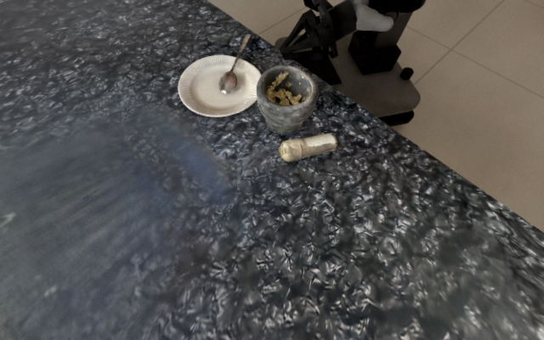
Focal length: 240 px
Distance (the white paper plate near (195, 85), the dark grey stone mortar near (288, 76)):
219 mm.
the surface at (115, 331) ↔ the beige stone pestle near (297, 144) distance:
383 mm.
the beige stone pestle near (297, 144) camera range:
429 mm.
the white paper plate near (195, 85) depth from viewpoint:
539 mm.
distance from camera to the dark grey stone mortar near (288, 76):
451 mm.
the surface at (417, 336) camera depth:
335 mm.
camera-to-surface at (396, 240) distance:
394 mm.
